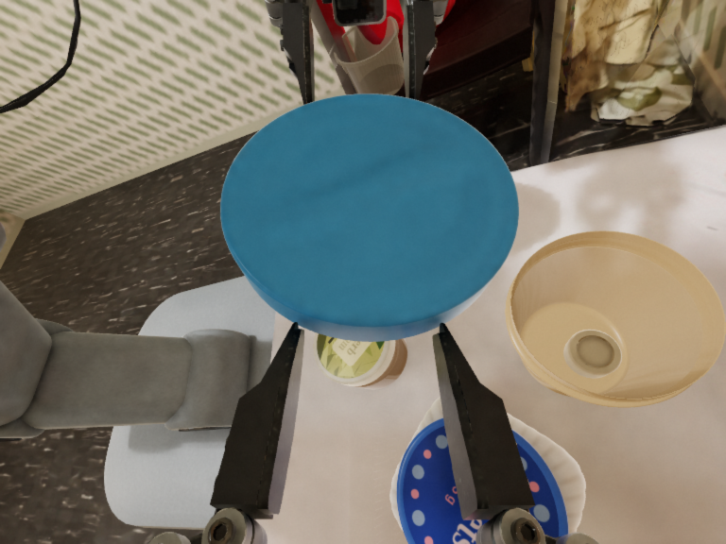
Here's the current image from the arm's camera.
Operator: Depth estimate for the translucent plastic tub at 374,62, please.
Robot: Roughly 25.3 in.
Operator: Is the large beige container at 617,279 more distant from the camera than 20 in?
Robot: Nope.
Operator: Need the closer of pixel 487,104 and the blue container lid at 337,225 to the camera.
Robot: The blue container lid at 337,225.
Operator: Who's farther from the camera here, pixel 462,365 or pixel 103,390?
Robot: Pixel 103,390.
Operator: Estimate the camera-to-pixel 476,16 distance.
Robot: Roughly 28.0 in.
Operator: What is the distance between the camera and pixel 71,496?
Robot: Roughly 44.1 in.
